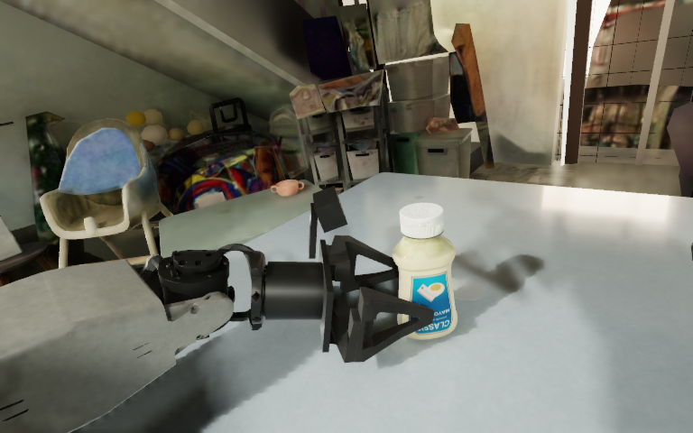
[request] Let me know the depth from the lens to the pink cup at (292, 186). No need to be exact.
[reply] 1.7 m
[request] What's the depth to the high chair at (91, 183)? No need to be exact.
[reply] 1.5 m
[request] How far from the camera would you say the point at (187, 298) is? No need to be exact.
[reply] 0.3 m
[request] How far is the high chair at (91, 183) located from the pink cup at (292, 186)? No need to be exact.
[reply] 0.8 m
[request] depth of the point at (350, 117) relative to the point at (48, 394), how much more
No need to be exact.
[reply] 1.8 m
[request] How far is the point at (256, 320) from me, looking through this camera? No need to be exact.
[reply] 0.3 m
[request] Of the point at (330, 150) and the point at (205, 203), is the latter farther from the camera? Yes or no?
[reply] No
